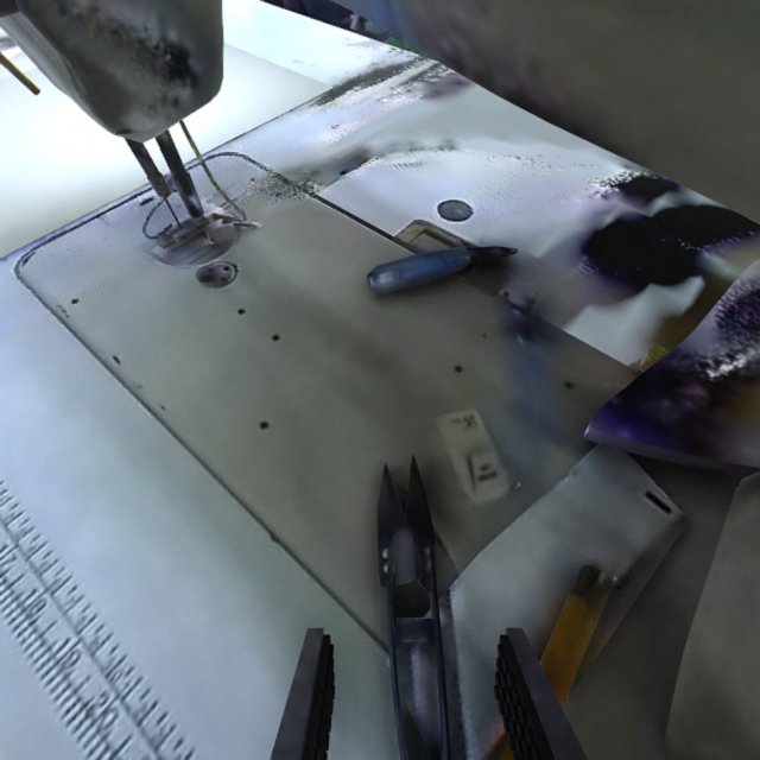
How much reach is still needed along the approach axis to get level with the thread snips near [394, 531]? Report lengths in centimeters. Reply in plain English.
The fingertips would draw level with the thread snips near [394, 531] after a forward move of 4.8 centimeters.
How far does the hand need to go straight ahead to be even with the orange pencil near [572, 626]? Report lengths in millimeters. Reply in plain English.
Depth-wise, along the approach, the orange pencil near [572, 626] lies in front of the fingers by 23 millimeters.
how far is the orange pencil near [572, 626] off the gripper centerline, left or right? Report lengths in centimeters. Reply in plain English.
To line the gripper up with the orange pencil near [572, 626], it needs to move 5.9 centimeters to the right.
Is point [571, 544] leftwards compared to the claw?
No.
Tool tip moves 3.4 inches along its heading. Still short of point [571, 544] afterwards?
No.
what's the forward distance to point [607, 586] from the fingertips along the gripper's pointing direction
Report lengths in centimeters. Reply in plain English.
The forward offset of point [607, 586] from the gripper's fingertips along the gripper's pointing direction is 3.1 centimeters.
